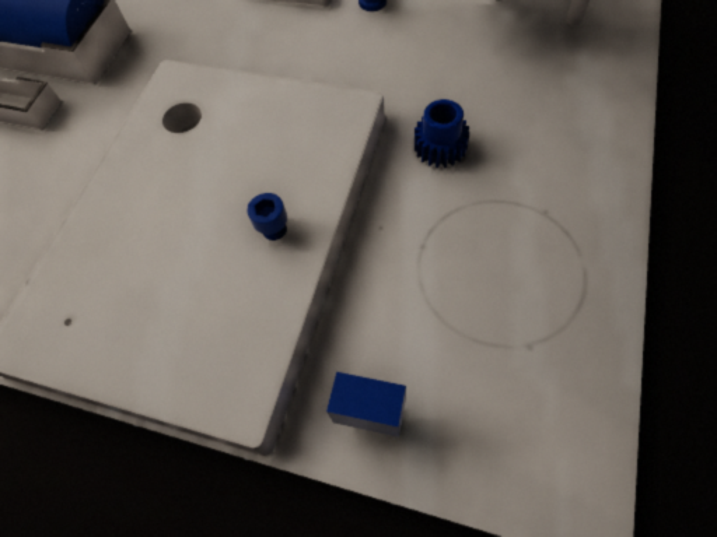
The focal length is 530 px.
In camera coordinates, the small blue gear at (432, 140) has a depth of 0.213 meters.
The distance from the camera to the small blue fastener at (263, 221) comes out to 0.181 meters.
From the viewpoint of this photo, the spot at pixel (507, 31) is 0.255 meters away.
